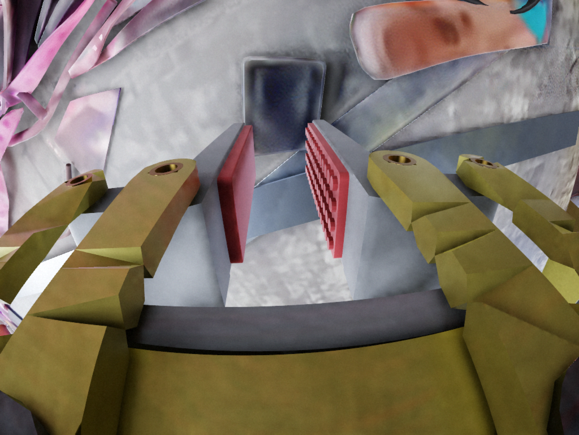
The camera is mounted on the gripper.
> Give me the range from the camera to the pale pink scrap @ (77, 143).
11 centimeters
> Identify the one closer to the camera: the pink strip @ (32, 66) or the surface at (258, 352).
The surface at (258, 352)
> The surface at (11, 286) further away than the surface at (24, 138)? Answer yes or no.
No
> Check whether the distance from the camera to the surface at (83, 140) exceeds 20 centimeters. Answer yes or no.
No
